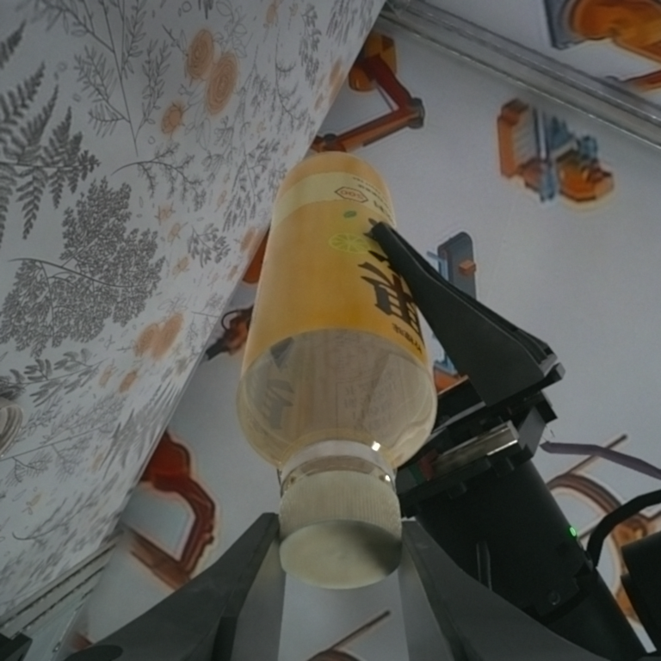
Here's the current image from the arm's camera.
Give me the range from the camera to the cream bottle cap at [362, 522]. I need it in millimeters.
120 millimeters.
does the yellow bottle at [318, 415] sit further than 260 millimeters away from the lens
No.
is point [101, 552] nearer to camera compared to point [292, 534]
No.
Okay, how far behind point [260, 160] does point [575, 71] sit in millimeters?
176 millimeters.
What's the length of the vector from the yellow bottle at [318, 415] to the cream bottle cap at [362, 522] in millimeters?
35 millimeters.
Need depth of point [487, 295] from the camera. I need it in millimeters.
670 millimeters.
